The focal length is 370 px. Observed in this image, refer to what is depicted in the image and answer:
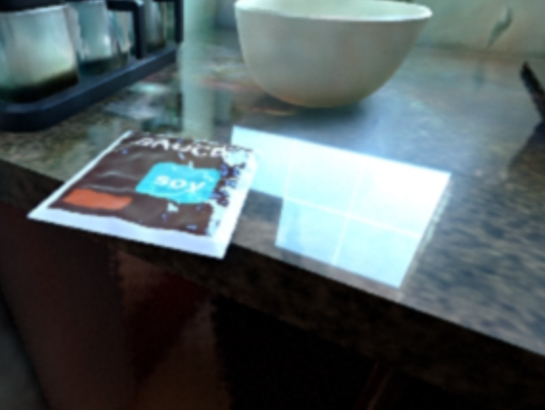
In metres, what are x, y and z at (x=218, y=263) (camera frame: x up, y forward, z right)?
(-0.030, 0.188, -0.029)

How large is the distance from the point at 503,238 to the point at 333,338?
9.9 centimetres

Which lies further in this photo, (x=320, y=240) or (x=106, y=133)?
(x=106, y=133)

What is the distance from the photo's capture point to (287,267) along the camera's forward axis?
6.83 inches

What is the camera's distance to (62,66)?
0.277m

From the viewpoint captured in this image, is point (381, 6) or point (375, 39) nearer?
point (375, 39)

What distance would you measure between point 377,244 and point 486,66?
18.29 inches

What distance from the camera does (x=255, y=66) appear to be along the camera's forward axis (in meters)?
0.331

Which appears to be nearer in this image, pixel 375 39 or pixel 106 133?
pixel 106 133

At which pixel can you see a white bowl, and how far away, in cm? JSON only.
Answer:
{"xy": [305, 33], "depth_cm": 28.6}

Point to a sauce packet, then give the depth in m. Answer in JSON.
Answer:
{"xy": [146, 179], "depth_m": 0.207}

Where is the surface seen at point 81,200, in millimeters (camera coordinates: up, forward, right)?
(3, 181, -101)

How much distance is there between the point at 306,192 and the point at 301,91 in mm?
129

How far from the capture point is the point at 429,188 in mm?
248

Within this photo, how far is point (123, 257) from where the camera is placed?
0.869ft

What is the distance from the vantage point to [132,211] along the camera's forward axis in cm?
17.8

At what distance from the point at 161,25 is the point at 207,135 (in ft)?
0.748

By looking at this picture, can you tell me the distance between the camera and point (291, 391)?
265mm

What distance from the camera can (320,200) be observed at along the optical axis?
0.727ft
